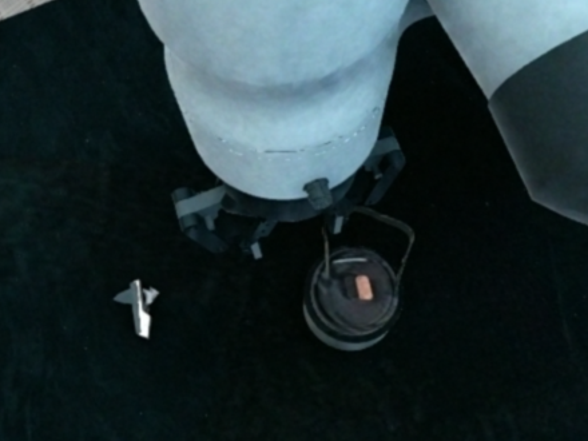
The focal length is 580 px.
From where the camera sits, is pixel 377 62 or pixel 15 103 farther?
pixel 15 103

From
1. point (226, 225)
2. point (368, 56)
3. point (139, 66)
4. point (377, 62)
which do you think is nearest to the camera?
point (368, 56)

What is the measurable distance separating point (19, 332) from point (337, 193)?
1.411 feet

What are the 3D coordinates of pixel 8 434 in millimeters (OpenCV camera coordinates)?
(-269, 202, 542)

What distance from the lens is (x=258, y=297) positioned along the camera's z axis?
58.5 cm

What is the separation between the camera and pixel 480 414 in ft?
1.787

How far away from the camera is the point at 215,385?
1.824 ft

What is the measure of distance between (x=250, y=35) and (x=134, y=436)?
1.589 ft

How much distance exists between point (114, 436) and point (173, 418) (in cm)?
5.6

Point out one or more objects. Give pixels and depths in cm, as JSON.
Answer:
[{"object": "lidded pot", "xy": [342, 340], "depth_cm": 51.0}]

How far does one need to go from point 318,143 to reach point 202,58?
5.9 cm

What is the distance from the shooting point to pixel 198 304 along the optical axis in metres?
0.583

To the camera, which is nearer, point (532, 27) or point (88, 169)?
point (532, 27)

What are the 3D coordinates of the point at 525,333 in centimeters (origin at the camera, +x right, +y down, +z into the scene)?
(23.0, 11.2, 57.0)

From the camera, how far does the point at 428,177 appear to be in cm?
62.8

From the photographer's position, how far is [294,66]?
16.3cm

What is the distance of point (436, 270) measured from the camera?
1.945 ft

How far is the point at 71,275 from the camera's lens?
1.949 feet
